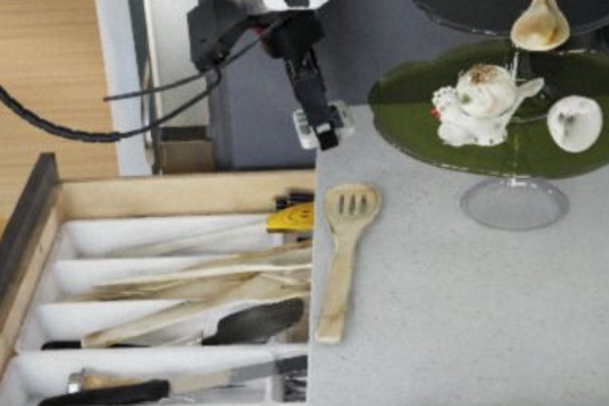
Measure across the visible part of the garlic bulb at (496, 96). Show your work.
True size ≈ 4.6 cm
Edges: (490, 117), (504, 69)
Size in pixels = √((504 - 490)² + (117 - 69)²) = 50 px
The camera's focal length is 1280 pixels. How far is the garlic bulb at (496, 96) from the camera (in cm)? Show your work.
Depth = focal length × true size / size in pixels = 1280 × 4.6 / 50 = 117.8 cm
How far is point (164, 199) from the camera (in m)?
1.61
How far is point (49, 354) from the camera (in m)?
1.35
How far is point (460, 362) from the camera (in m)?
1.10
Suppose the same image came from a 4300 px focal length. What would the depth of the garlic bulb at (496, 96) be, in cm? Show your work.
Depth = focal length × true size / size in pixels = 4300 × 4.6 / 50 = 395.6 cm
